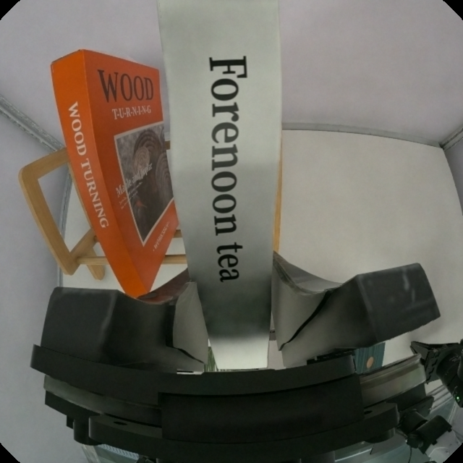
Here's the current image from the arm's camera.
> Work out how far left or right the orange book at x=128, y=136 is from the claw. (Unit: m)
0.107 metres to the left.
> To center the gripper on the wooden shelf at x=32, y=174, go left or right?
Left.
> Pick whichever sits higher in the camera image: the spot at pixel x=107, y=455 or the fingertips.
The fingertips.
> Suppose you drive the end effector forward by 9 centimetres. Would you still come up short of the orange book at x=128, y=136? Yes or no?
Yes.
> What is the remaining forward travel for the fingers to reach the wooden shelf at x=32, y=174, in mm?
Approx. 136 millimetres.
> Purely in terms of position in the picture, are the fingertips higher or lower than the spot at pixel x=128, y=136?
Lower.
